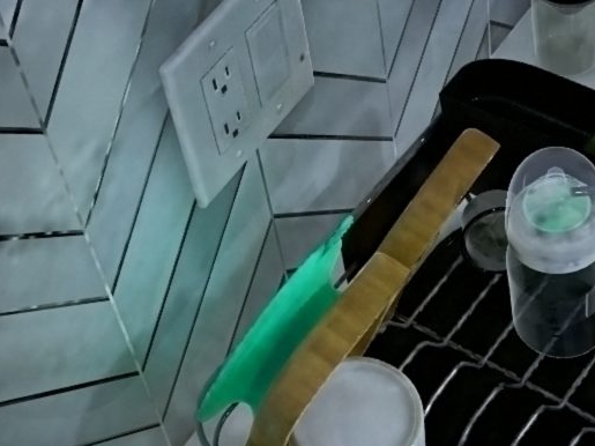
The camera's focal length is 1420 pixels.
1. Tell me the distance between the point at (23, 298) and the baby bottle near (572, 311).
34.8 centimeters
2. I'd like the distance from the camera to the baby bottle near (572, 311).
91.0 centimeters
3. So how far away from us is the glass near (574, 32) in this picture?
115.6 centimeters
